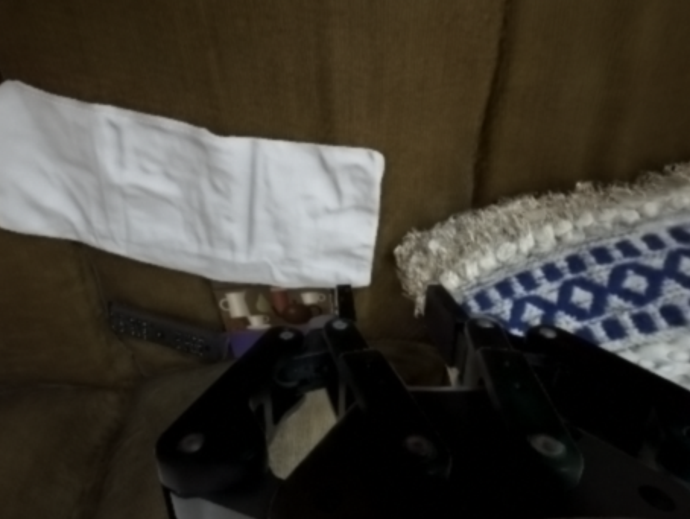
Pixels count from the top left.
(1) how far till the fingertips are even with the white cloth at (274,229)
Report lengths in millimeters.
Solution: About 249 millimeters.
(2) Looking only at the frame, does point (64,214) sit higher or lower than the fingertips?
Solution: Higher.
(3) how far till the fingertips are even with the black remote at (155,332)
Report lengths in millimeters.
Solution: About 276 millimeters.
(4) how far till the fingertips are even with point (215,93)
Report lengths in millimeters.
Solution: About 242 millimeters.
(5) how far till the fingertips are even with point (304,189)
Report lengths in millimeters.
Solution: About 246 millimeters.
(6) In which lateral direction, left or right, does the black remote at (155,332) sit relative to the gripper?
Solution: Left.
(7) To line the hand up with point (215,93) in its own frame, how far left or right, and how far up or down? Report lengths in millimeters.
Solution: Left by 142 millimeters and up by 118 millimeters.
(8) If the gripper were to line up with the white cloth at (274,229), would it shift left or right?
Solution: Left.
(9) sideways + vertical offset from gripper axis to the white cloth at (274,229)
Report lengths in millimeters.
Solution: Left by 88 millimeters and down by 25 millimeters.
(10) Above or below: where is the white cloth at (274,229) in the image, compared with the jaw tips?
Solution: Above.
